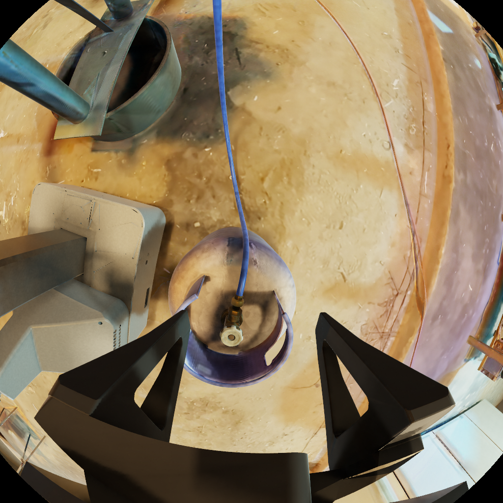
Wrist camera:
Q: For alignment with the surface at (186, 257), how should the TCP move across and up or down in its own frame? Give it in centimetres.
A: 15 centimetres to the left, 13 centimetres down
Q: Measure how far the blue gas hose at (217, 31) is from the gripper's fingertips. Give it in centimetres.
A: 38 centimetres
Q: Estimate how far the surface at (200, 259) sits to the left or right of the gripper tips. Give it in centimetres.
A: 11 centimetres to the left
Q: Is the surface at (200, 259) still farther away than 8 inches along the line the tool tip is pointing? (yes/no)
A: Yes
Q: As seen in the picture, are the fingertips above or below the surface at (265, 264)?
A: Below
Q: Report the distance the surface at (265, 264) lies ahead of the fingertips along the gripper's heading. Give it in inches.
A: 12 inches
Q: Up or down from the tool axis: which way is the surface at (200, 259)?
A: Down
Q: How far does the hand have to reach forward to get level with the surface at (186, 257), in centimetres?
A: 32 centimetres
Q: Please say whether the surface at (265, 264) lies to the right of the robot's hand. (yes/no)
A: Yes
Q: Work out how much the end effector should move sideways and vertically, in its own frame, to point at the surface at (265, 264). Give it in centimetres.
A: 2 centimetres to the right, 14 centimetres down
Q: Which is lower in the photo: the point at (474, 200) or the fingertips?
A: The fingertips
